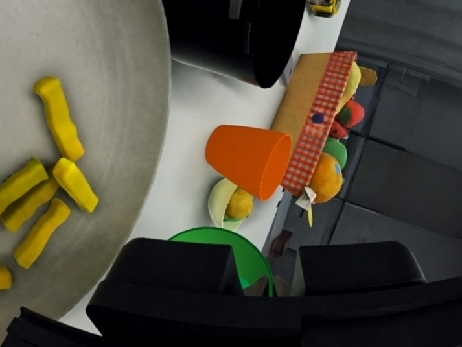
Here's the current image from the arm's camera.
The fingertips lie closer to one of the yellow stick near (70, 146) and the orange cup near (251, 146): the yellow stick.
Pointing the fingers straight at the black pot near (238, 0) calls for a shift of 17 mm to the left and 140 mm up.
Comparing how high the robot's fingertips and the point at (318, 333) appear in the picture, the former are higher.
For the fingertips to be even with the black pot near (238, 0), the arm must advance 51 mm.
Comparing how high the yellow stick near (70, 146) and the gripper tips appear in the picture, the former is higher.
